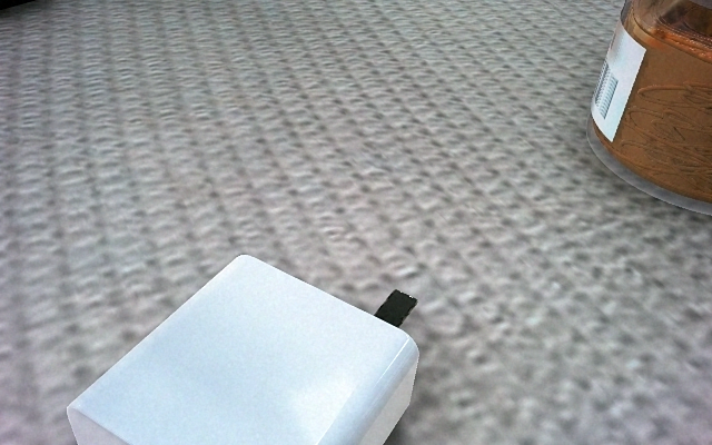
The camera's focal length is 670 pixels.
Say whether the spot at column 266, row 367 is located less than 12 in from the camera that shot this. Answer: yes
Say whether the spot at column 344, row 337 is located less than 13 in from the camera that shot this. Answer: yes
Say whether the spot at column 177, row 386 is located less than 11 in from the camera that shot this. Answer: yes
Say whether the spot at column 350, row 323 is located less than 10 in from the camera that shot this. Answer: yes
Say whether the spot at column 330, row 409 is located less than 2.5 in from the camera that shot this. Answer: no
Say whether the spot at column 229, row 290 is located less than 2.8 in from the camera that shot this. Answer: no
